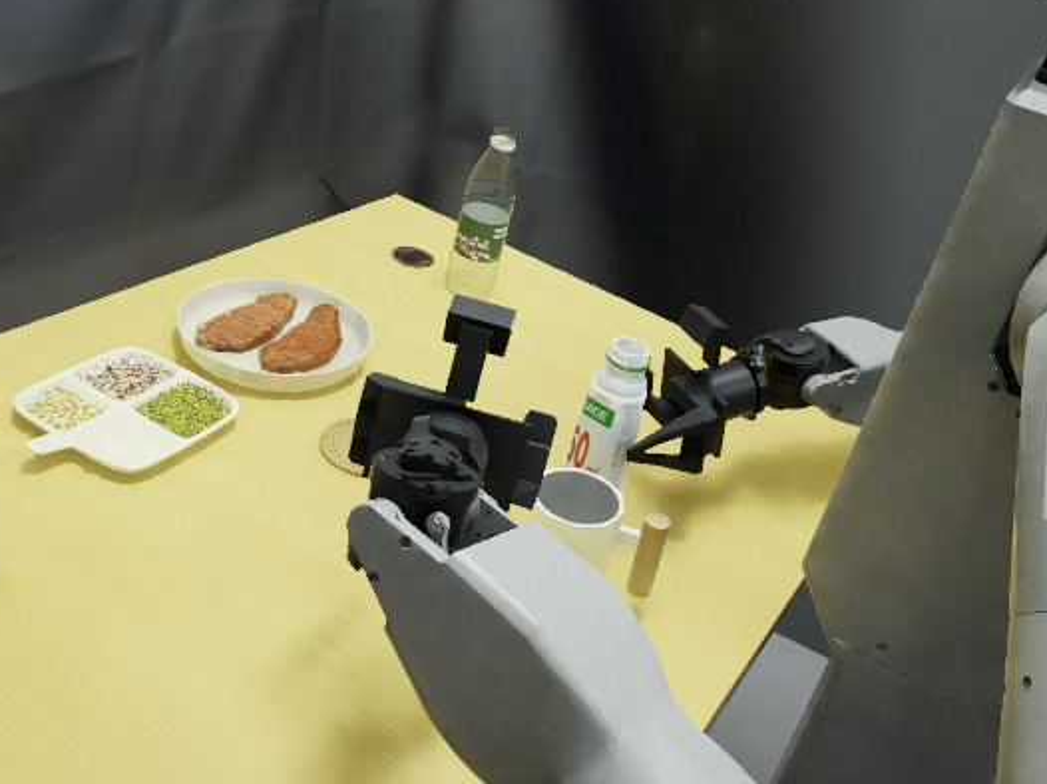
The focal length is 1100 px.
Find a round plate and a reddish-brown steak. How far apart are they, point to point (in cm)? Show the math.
Round plate: pixel (209, 297), depth ≈ 126.1 cm
Reddish-brown steak: pixel (283, 353), depth ≈ 119.9 cm
Gap in the image plane ≈ 11.8 cm
Depth gap = 126.1 − 119.9 = 6.2 cm
Straight-line distance = √(gap in the image plane² + depth gap²) = √(11.8² + 6.2²) = 13.3 cm
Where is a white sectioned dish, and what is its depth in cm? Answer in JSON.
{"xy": [104, 432], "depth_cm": 103.7}
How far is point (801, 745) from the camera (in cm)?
99.4
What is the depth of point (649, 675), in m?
0.57
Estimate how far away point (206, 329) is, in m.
1.21
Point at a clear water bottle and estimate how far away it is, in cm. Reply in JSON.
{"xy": [474, 261], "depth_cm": 139.9}
